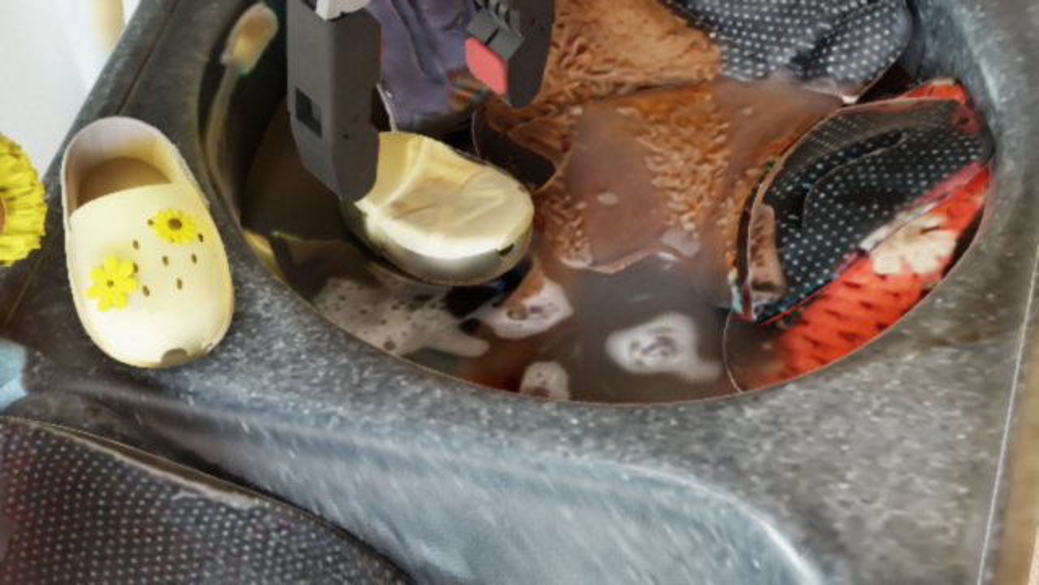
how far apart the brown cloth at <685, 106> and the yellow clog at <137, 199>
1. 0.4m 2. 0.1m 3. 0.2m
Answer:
1
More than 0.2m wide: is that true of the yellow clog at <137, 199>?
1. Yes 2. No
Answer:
2
